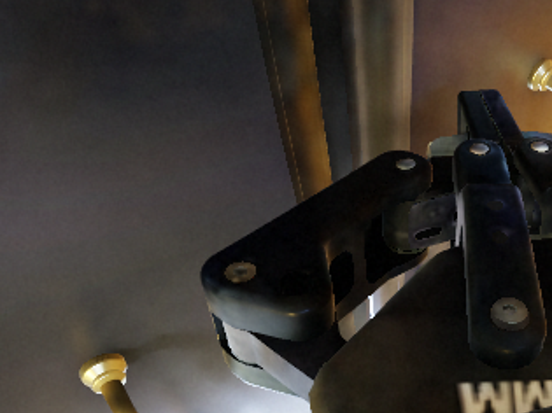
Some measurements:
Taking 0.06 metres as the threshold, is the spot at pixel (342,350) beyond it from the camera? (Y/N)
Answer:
Y.
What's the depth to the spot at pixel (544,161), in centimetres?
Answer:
10.9
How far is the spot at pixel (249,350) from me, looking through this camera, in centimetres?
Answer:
9.7
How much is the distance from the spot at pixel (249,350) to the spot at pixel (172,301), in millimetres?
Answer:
73
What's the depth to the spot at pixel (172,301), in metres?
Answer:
0.164
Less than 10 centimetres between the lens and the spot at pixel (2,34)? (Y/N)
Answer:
Y.
